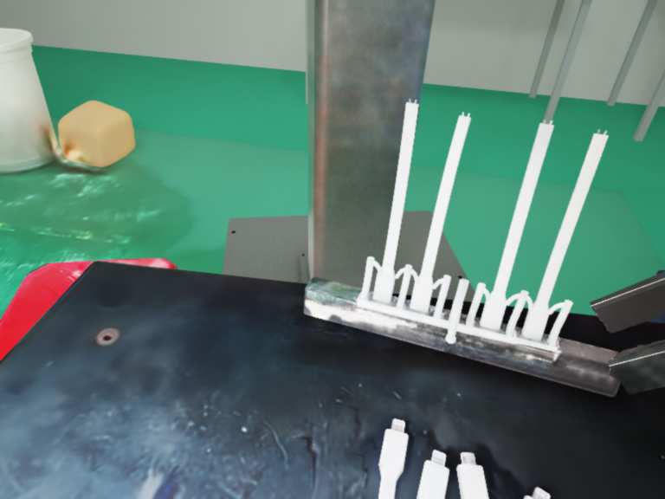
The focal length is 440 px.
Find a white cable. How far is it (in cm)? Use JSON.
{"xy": [519, 218], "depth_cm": 23.0}
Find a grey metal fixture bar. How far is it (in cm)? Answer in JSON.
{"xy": [582, 369], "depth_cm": 23.5}
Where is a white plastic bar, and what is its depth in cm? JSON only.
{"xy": [361, 303], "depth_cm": 26.1}
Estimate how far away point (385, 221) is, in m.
0.73
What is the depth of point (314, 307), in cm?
27.4
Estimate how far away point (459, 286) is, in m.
0.25
